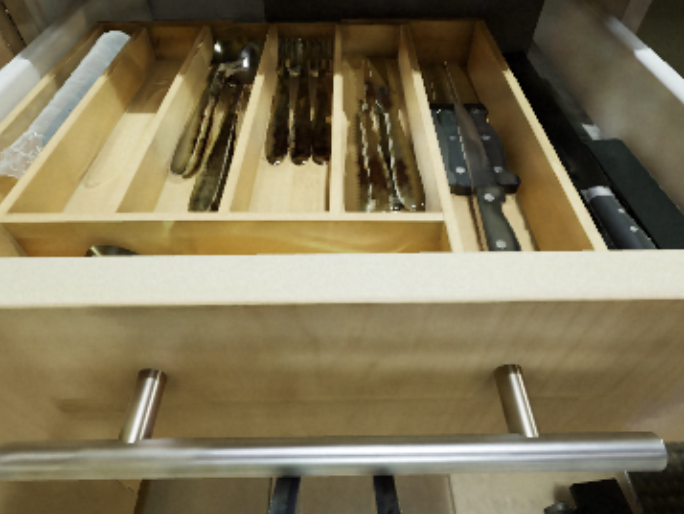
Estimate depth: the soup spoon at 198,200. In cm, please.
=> Roughly 27.4 centimeters from the viewpoint.
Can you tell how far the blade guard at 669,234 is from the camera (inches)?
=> 10.4 inches from the camera.
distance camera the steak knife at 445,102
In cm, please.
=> That's 37.5 centimeters.
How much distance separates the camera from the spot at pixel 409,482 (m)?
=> Looks like 0.837 meters.
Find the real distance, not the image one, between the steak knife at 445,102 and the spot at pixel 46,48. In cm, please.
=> Just about 32.2 centimeters.
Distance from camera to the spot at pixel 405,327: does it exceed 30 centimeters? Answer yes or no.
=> no
